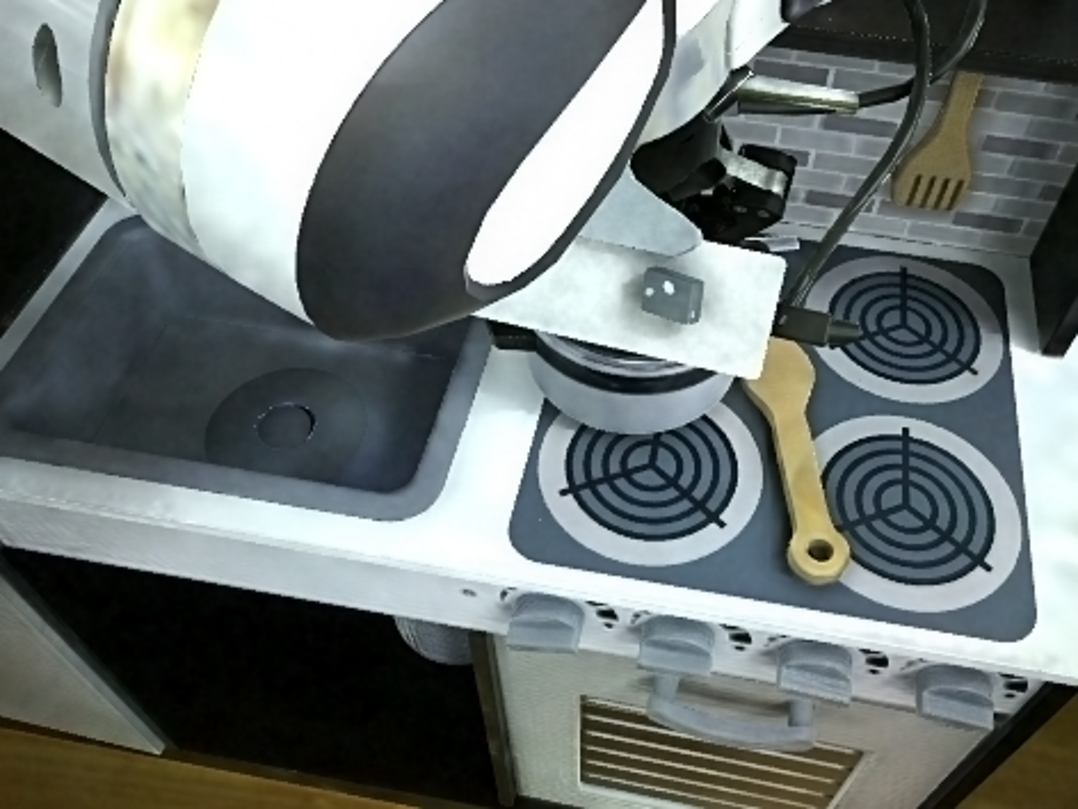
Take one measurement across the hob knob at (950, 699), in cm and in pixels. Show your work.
True span ≈ 3.9 cm
Edges: (916, 699), (993, 699)
Span in the image = 993 − 916 = 77 px
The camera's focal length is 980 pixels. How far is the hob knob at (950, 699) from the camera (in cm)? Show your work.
Distance from the camera = focal length × true span / span in the image = 980 × 3.9 / 77 = 49.6 cm
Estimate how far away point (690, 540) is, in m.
0.485
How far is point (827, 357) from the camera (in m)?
0.563
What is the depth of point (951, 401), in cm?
54.7
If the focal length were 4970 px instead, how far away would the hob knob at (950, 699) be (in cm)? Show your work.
Distance from the camera = focal length × true span / span in the image = 4970 × 3.9 / 77 = 251.7 cm
